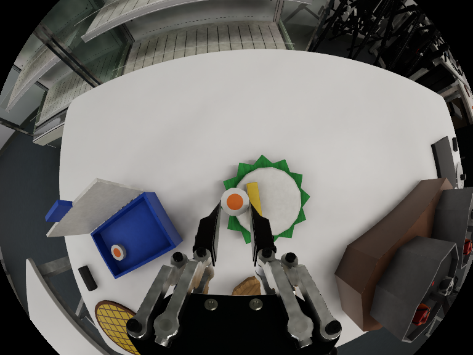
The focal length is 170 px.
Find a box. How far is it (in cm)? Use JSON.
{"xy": [156, 231], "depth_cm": 20.0}
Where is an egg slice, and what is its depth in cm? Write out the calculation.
Pixel: (234, 196)
Edges: (221, 201), (248, 201)
Span in the image = 248 - 221 = 27 px
Real span ≈ 2.3 cm
Distance from the camera = focal length × real span / span in the image = 170 × 2.3 / 27 = 14.5 cm
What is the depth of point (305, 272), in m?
0.068
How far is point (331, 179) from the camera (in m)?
0.221
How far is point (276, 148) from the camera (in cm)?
22.4
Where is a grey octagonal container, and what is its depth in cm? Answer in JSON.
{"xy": [400, 282], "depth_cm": 10.4}
